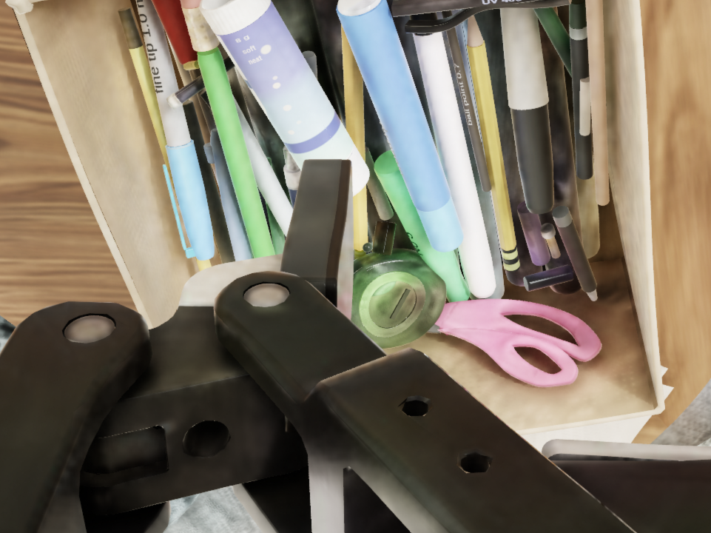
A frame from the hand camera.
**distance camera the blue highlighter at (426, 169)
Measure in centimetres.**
Close to 43 cm.

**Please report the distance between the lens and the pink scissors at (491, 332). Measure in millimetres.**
Maybe 489 mm.

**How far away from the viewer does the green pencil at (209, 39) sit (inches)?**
It's about 16 in away.

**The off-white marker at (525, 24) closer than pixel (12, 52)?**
Yes.

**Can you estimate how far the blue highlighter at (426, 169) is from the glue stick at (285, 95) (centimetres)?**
It's about 6 cm.

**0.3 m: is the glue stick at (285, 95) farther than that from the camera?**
Yes.

